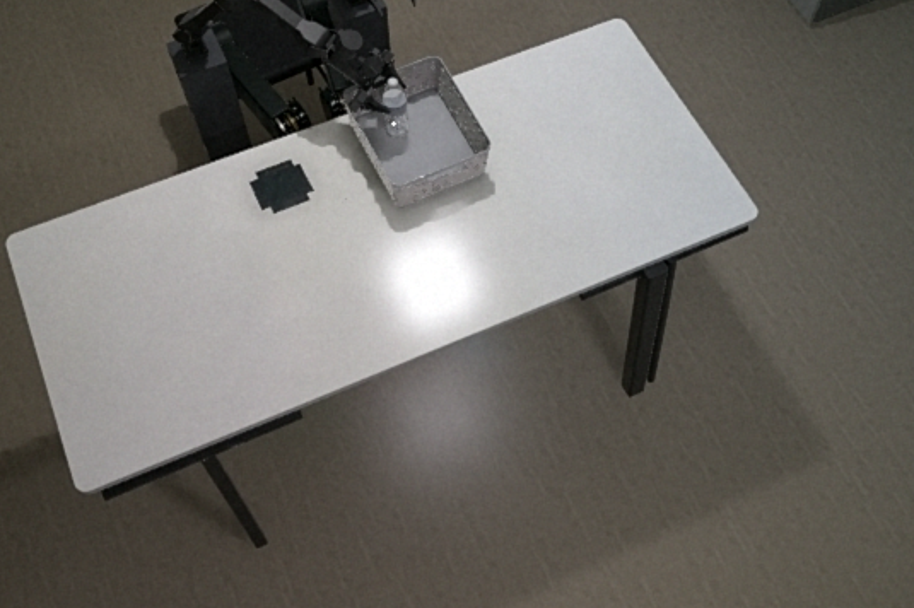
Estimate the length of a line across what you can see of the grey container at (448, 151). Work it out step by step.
Actual size ≈ 30.1 cm
Edge pixels: (366, 151), (471, 108)
Size in pixels = √((471 - 366)² + (151 - 108)²) = 113 px
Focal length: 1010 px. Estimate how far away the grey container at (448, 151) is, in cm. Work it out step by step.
Distance from the camera = focal length × actual size / size in pixels = 1010 × 30.1 / 113 = 269.0 cm
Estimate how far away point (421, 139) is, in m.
2.764
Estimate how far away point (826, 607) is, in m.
2.972
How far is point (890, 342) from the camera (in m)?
3.366
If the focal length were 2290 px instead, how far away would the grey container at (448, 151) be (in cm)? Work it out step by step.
Distance from the camera = focal length × actual size / size in pixels = 2290 × 30.1 / 113 = 610.0 cm
